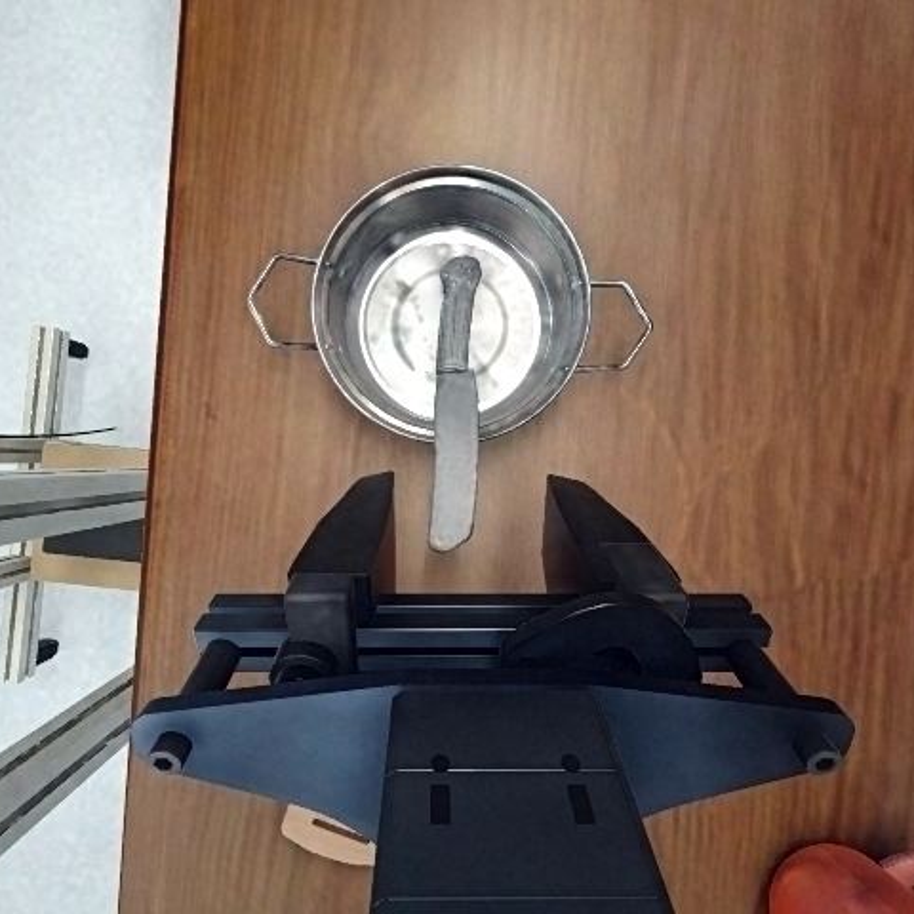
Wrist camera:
lateral and vertical gripper move to the grey knife: 1 mm left; 2 mm up
fingers closest to pixel (296, 77) or the silver pot at (389, 244): The silver pot at (389, 244)
gripper line-up move for pixel (469, 212): 4 mm right; 76 mm up
end effector advance needed to reach the grey knife: 48 mm
end effector to pixel (469, 212) axial: 106 mm
